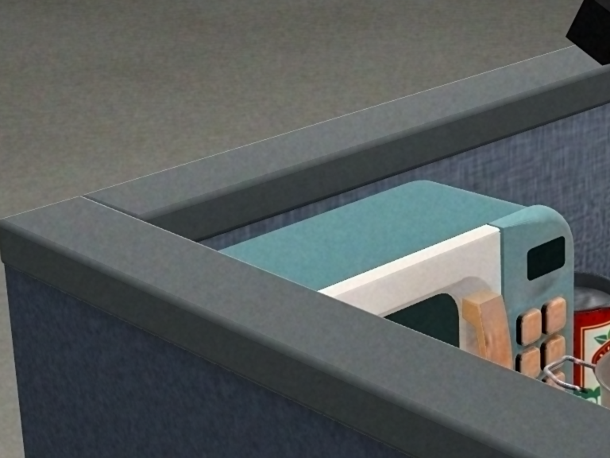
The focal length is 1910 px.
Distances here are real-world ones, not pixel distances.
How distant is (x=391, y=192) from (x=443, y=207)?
40 millimetres

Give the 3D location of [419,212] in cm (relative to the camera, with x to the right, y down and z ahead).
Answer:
(6.2, -0.9, 103.1)

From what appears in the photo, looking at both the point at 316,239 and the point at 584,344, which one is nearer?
the point at 316,239

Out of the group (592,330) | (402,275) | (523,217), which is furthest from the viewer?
(592,330)

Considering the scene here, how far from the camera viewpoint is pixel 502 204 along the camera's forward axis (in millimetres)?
1038

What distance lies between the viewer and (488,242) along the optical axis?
3.272ft

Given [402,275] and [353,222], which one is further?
[353,222]

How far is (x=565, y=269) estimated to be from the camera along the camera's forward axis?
41.26 inches

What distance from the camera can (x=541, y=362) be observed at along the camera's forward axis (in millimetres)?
1050

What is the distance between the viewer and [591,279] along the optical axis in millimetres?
1139

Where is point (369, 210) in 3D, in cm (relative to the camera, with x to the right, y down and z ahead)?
(3.5, -1.0, 103.9)

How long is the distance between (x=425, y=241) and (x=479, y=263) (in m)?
0.03

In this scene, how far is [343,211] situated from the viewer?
103.8cm

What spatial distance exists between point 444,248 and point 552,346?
0.11 meters

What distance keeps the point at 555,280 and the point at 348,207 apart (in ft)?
0.39

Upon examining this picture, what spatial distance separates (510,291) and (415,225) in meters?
0.06

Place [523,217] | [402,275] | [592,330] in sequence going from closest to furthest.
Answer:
[402,275] → [523,217] → [592,330]

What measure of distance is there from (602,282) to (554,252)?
0.354ft

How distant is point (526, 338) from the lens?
1031 mm

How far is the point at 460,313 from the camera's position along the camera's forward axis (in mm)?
1009

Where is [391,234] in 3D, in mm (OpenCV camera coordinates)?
(45, 3, 1001)

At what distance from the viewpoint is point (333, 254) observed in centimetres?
97.9
